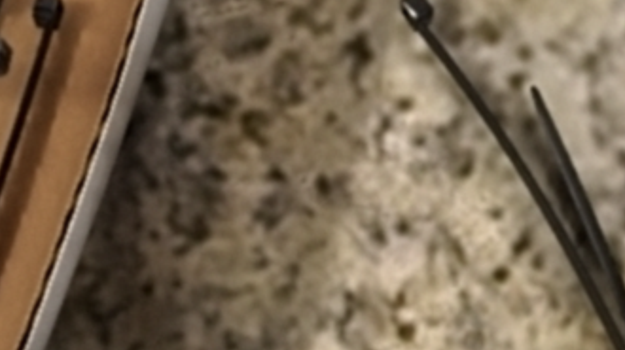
1. distance from camera to point (457, 106)?
38.6 cm.
2. Range to point (235, 332)?
36.1 cm.
3. Could you estimate how far point (114, 188) is from the camera?
37.4 cm.
4. Please report the distance between the lens and point (260, 197).
37.4 cm.
5. what is distance of point (131, 116) to the camera
38.2 cm.
